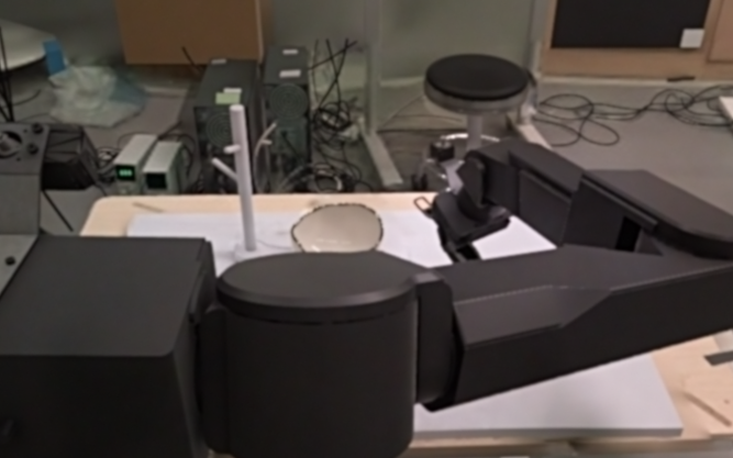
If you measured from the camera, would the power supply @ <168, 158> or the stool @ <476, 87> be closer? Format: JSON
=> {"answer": "stool"}
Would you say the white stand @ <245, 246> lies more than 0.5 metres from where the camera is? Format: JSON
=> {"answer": true}
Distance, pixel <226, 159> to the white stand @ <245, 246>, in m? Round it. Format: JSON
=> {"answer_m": 1.3}
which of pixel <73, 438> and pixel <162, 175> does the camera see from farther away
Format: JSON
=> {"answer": "pixel <162, 175>"}
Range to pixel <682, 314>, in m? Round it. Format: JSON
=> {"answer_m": 0.6}
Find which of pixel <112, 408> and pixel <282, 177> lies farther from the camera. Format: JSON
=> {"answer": "pixel <282, 177>"}
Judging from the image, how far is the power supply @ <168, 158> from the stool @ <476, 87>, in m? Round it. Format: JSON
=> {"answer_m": 1.1}
